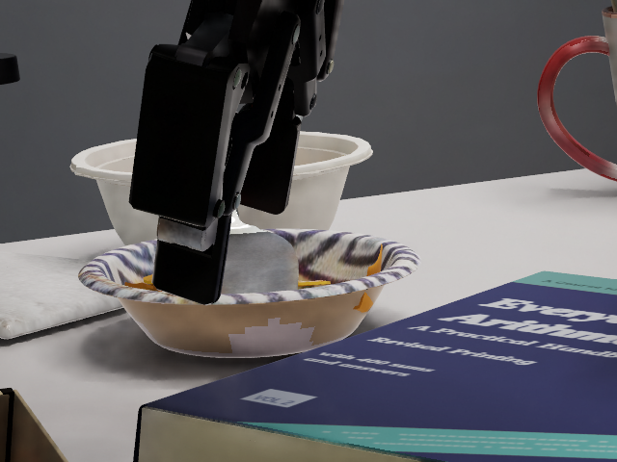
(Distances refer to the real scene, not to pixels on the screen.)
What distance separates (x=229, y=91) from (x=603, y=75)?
198.5 centimetres

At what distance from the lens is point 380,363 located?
0.782 metres

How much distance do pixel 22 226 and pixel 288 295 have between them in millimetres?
1461

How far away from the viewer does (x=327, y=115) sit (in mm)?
2479

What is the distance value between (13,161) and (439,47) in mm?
509

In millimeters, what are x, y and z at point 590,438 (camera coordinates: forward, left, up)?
(679, -86, -63)

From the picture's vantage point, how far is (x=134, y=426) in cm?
86.3

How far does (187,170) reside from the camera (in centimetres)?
68.6

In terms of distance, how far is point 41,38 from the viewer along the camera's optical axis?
2.331 m

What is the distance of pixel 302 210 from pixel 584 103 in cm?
154.2

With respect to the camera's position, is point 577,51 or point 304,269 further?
point 577,51

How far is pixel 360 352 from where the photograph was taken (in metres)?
0.798

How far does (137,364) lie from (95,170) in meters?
0.173

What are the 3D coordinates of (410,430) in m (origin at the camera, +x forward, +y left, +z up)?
(0.695, -0.032, -0.062)

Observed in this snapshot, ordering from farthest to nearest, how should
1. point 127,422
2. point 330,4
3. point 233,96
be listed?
1. point 127,422
2. point 330,4
3. point 233,96

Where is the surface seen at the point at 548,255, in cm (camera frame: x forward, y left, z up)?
(114.9, -12.3, -1.3)

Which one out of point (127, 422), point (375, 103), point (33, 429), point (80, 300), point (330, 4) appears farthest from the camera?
point (375, 103)

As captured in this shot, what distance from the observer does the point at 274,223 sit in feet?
3.627

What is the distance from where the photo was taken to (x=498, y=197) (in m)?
1.318

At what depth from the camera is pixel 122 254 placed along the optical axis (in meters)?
1.022

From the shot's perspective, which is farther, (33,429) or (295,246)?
(295,246)

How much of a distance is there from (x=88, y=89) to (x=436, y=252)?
4.067 ft

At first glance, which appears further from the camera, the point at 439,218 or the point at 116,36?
the point at 116,36
